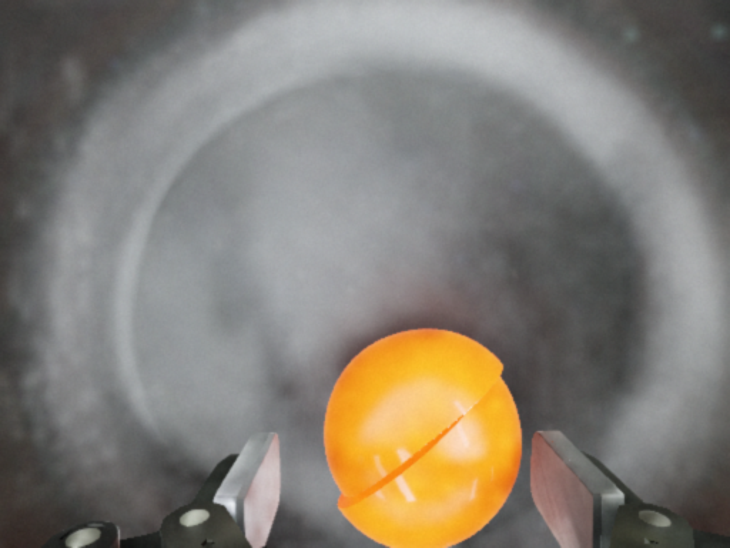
(1) Which sits in front relative to the camera, the spot at (592,313) or the toy tomato near (452,427)?
Solution: Going with the toy tomato near (452,427).
(2) How far is the spot at (592,313) located from the toy tomato near (452,427)? Give it in mm.
Solution: Just about 76 mm.
(3) Find the depth of the spot at (127,102). Give it in mm.
Solution: Its depth is about 144 mm.
